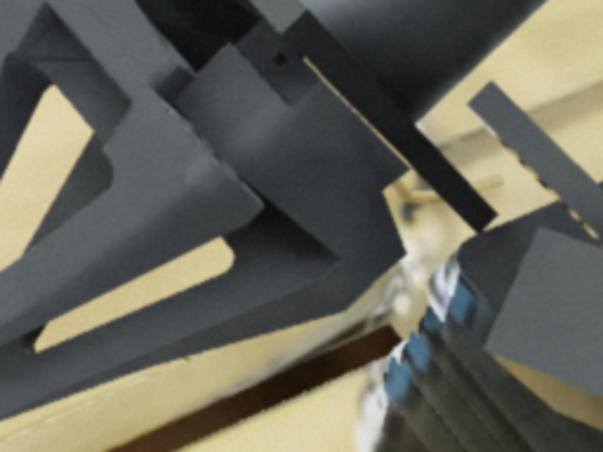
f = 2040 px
**Question:** What depth does the camera see the point at (502, 295) at? Answer in centimetres. Answer in JSON.
**Answer:** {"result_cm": 41.7}

**Question:** From where this photo was taken, how far away is the point at (267, 302)? Answer in centimetres. Answer in JSON.
**Answer:** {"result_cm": 39.3}

**Question:** Depth to the point at (243, 168), please. Answer in centimetres. Answer in JSON.
**Answer:** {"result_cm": 34.8}

**Question:** Q: distance between the point at (67, 262) and the point at (239, 175)? Answer in centimetres. Answer in JSON.
**Answer:** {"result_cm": 3.4}

